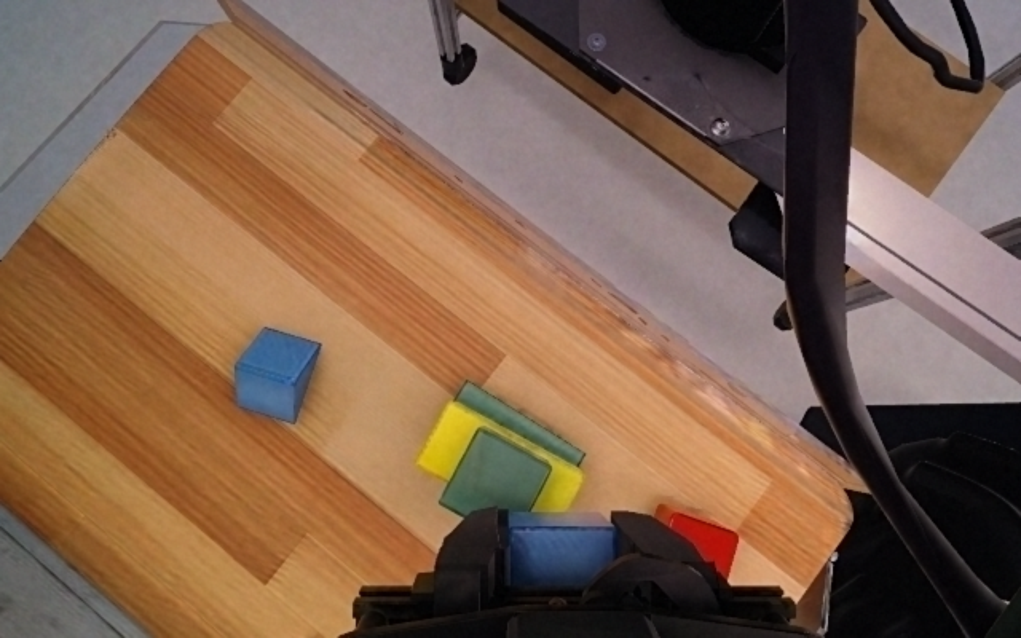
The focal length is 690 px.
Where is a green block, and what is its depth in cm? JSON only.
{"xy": [514, 471], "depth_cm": 23.2}
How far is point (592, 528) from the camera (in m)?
0.18
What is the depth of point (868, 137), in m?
0.72
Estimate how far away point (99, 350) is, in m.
0.33
